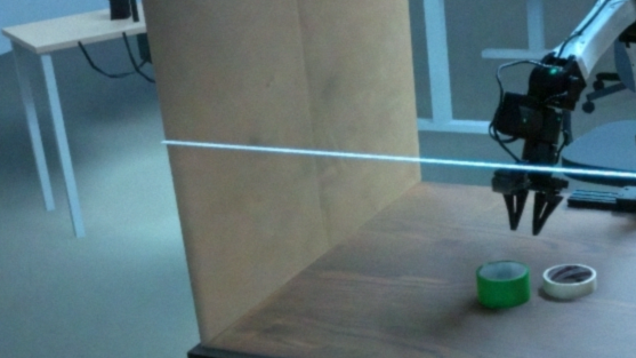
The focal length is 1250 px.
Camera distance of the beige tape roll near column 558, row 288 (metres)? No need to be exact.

about 2.1 meters

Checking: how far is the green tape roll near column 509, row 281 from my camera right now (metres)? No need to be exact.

about 2.0 meters

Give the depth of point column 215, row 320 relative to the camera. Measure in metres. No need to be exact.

about 2.1 meters

